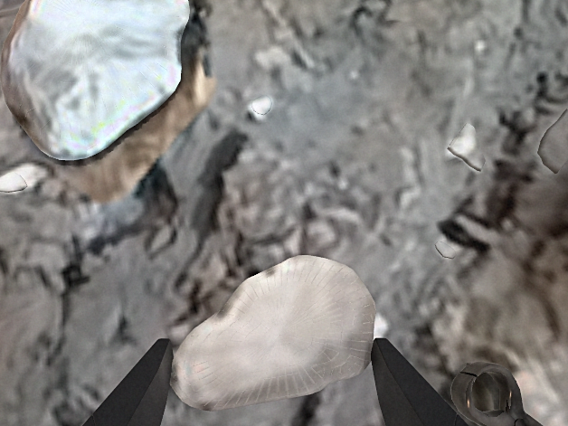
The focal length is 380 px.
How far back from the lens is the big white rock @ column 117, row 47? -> The distance between the lens and the big white rock @ column 117, row 47 is 20.6 cm.
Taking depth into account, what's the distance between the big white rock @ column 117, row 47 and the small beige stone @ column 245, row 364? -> The real-world distance between the big white rock @ column 117, row 47 and the small beige stone @ column 245, row 364 is approximately 18.1 cm.
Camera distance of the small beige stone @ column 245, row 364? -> The picture puts the small beige stone @ column 245, row 364 at a depth of 12.9 cm.
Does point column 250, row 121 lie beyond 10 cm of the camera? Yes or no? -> Yes
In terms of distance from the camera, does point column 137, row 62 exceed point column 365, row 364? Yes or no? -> Yes
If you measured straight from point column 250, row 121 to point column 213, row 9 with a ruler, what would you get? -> The estimated distance from point column 213, row 9 to point column 250, row 121 is 8.2 cm.
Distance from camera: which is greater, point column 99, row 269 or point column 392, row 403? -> Of point column 99, row 269 and point column 392, row 403, the camera is farther from point column 99, row 269.
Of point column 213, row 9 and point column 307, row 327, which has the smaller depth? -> Between point column 213, row 9 and point column 307, row 327, the one closer to the camera is point column 307, row 327.
